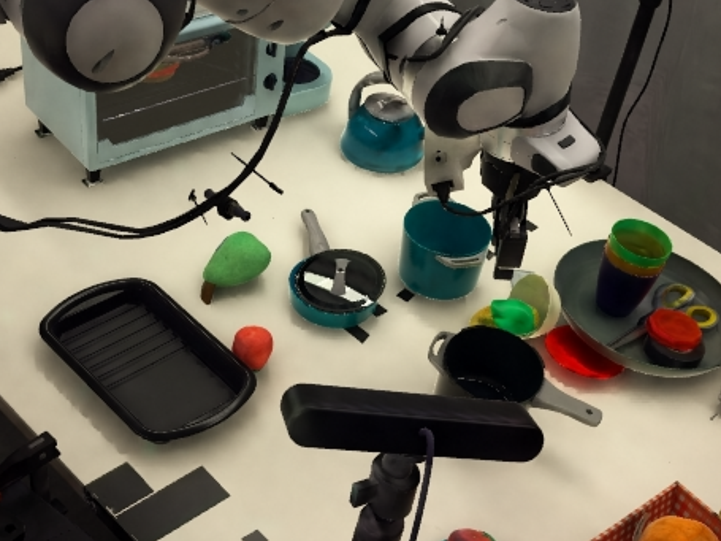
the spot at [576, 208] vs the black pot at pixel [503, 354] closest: The black pot at pixel [503, 354]
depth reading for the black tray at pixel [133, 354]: 4.3 ft
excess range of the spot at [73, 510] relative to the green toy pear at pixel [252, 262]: 2.3 ft
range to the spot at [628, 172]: 7.2 ft
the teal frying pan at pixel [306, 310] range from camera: 4.5 ft
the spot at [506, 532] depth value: 3.9 ft
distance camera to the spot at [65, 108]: 4.9 ft
